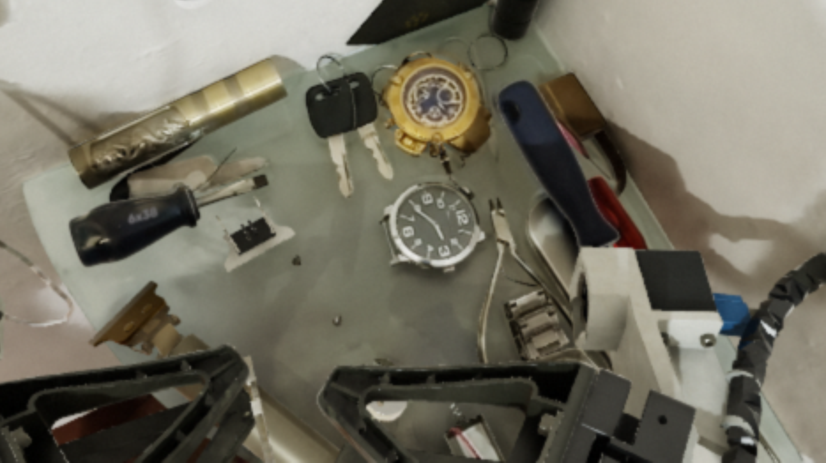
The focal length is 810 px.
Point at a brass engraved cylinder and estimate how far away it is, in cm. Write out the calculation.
Location: (221, 108)
Opposite edges: (76, 171), (279, 75)
Size in the image = sqrt((279 - 76)^2 + (171 - 75)^2) = 225 px
Actual size ≈ 10.7 cm
Distance from the camera = focal length * actual size / size in the image = 810 * 10.7 / 225 = 38.5 cm
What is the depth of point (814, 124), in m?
0.285
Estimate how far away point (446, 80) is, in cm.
42.8
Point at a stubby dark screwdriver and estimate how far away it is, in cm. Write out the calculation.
Location: (98, 230)
Opposite edges: (74, 244), (267, 180)
Size in the image = sqrt((267 - 74)^2 + (244 - 180)^2) = 203 px
Actual size ≈ 9.4 cm
Distance from the camera = focal length * actual size / size in the image = 810 * 9.4 / 203 = 37.5 cm
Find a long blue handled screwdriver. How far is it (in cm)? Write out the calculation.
Location: (561, 184)
Opposite edges: (535, 178), (575, 155)
Size in the image = sqrt((575 - 535)^2 + (178 - 155)^2) = 46 px
Actual size ≈ 2.3 cm
Distance from the camera = focal length * actual size / size in the image = 810 * 2.3 / 46 = 40.5 cm
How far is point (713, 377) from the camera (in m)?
0.275
